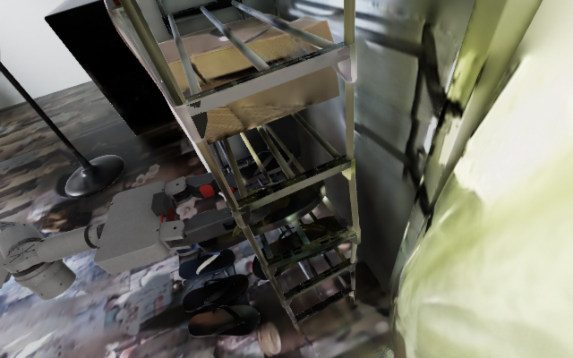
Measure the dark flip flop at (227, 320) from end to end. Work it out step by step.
True span ≈ 24.8 cm
Edge pixels: (189, 321), (259, 320)
Apparent span = √((259 - 189)² + (321 - 320)²) = 70 px
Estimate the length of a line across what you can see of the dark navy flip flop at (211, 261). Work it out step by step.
True span ≈ 23.5 cm
Edge pixels: (178, 271), (235, 255)
Apparent span = √((235 - 178)² + (271 - 255)²) = 59 px
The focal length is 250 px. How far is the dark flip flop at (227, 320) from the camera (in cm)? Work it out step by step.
Depth = focal length · true span / apparent span = 250 · 24.8 / 70 = 88.6 cm
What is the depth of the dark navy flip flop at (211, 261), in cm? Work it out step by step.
Depth = focal length · true span / apparent span = 250 · 23.5 / 59 = 99.6 cm
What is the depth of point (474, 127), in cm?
33.6
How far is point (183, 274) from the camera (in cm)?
100.9
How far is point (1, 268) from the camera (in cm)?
62.2
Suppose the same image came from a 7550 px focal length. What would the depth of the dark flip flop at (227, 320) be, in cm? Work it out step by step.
Depth = focal length · true span / apparent span = 7550 · 24.8 / 70 = 2674.9 cm
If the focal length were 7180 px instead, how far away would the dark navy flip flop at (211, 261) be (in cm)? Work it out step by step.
Depth = focal length · true span / apparent span = 7180 · 23.5 / 59 = 2859.8 cm
